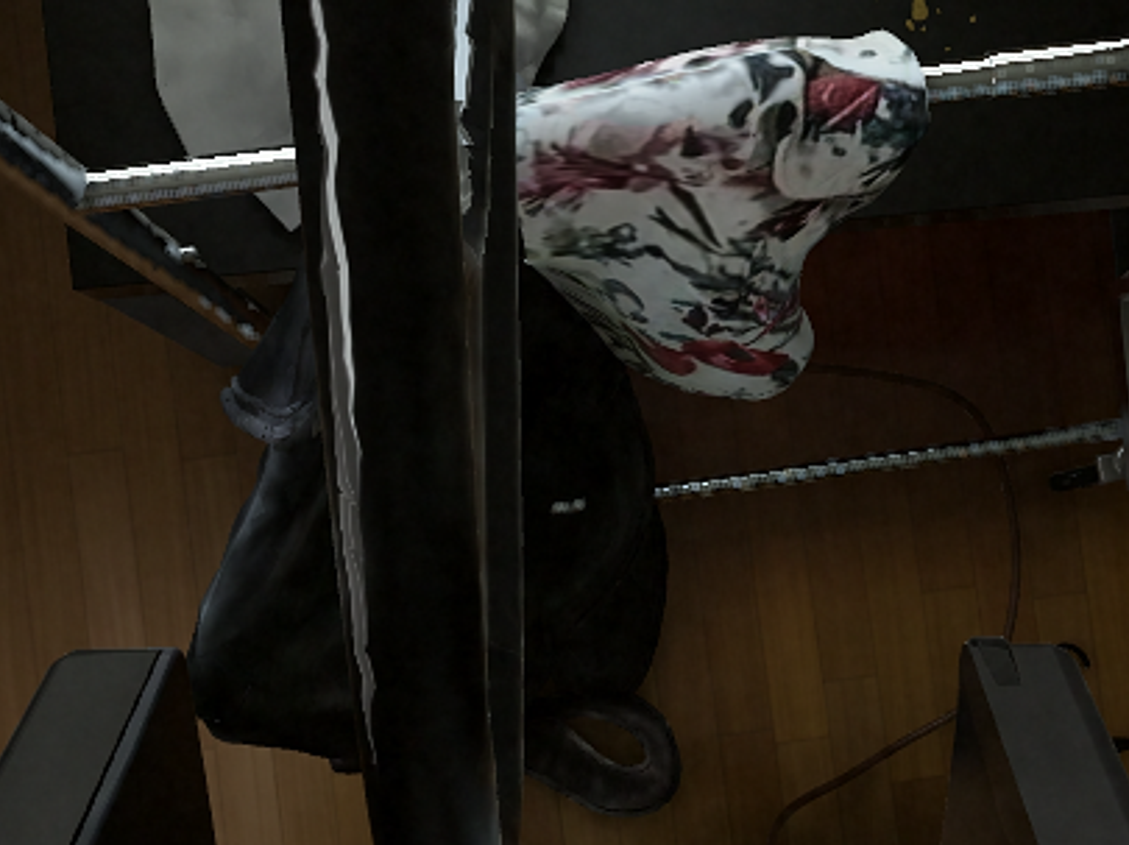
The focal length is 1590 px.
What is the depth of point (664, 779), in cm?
147.5
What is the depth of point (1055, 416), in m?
1.538
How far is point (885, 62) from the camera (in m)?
0.656
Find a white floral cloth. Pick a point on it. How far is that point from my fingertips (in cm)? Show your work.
Where the fingertips would meet: pixel (570, 764), depth: about 9.8 cm
White floral cloth: pixel (687, 179), depth: about 69.7 cm
Ahead = object depth - fingertip depth = 69.7 - 9.8 = 59.9 cm
Right of the fingertips: about 3.2 cm
Down from the fingertips: about -15.7 cm
Distance = sqrt(ahead^2 + right^2 + down^2) = sqrt(59.9^2 + 3.2^2 + (-15.7)^2) = 62.0 cm
